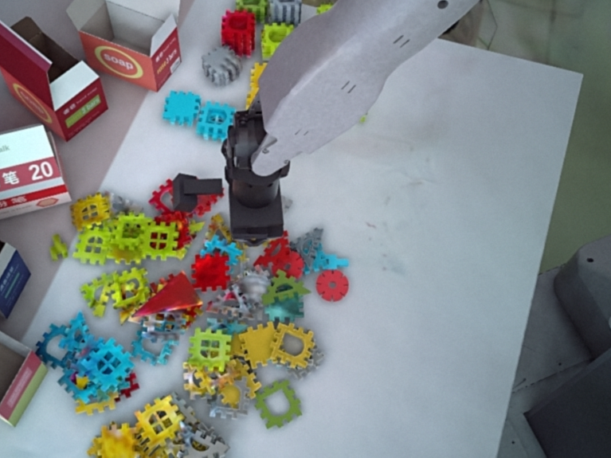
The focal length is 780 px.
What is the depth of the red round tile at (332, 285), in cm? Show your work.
Actual size ≈ 4.3 cm
Endpoints: (316, 285), (348, 285)
Size in the image = 348 - 316 = 32 px
Distance = focal length * actual size / size in the image = 780 * 4.3 / 32 = 104.8 cm
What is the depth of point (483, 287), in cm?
105.6
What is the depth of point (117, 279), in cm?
102.6
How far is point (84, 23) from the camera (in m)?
1.152
